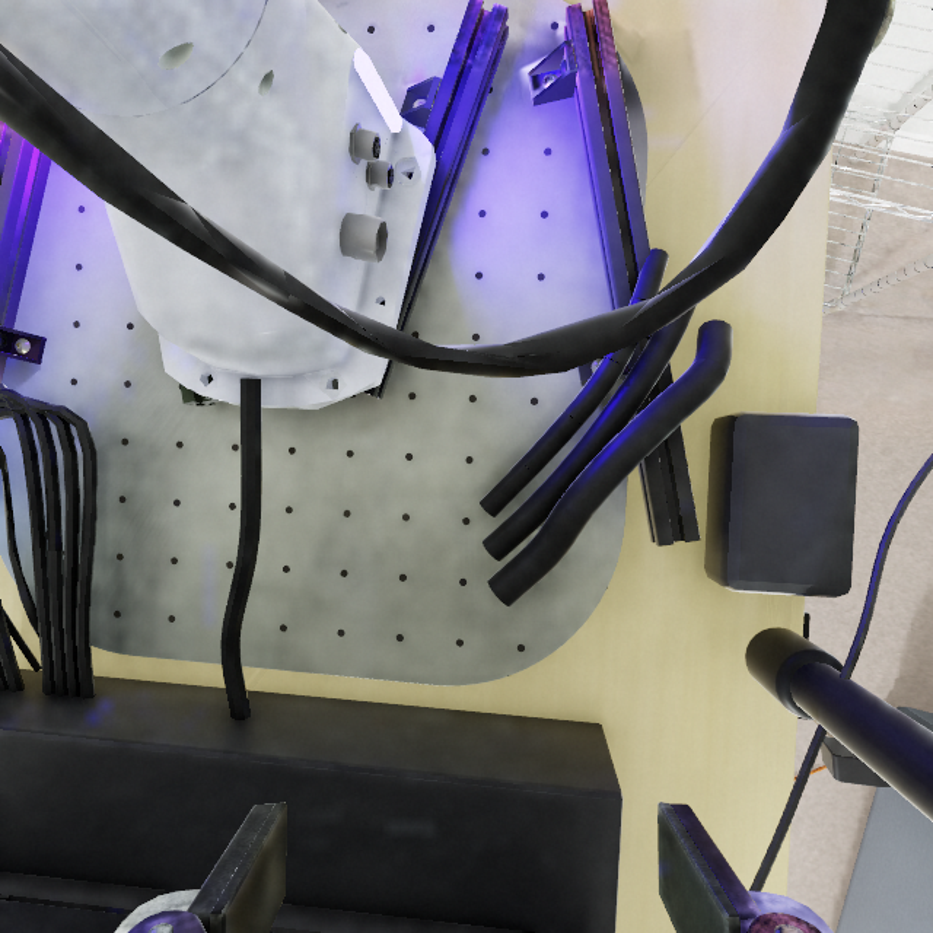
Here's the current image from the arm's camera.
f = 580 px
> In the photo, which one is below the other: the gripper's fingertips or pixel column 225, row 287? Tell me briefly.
In the photo, the gripper's fingertips are below pixel column 225, row 287.
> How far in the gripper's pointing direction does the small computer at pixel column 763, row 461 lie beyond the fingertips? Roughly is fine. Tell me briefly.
18 centimetres along the approach axis.
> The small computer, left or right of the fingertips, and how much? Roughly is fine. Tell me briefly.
17 centimetres to the right, approximately.
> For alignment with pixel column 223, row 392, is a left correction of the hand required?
Yes
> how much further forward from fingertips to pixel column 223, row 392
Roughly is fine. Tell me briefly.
20 centimetres more.
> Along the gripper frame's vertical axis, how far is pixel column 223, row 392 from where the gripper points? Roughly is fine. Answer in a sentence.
In the end effector's frame, the vertical correction needed to align with pixel column 223, row 392 is 14 centimetres up.
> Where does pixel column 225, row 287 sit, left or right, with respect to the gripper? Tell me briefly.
My answer: left.
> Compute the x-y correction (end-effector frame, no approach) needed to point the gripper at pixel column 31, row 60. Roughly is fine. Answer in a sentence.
The offset is 14 centimetres to the left and 23 centimetres up.
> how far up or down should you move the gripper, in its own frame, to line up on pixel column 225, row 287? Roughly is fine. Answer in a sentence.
The up/down offset of pixel column 225, row 287 from the tool axis, in the gripper's own frame, is 18 centimetres up.
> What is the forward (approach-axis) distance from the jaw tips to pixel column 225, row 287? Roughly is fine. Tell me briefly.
About 13 centimetres along the axis.
